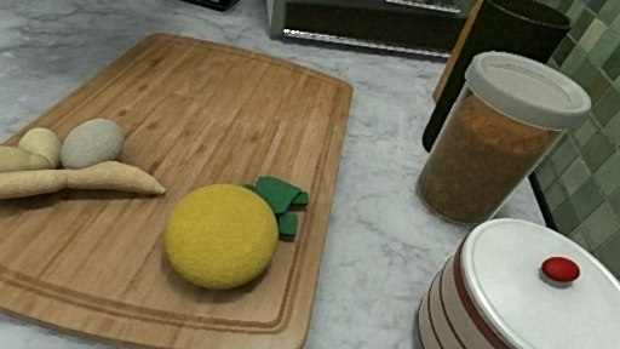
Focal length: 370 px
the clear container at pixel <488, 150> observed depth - 12 inches
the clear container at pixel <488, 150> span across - 3 inches
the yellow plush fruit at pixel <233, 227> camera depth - 10 inches
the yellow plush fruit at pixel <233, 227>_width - 4 inches
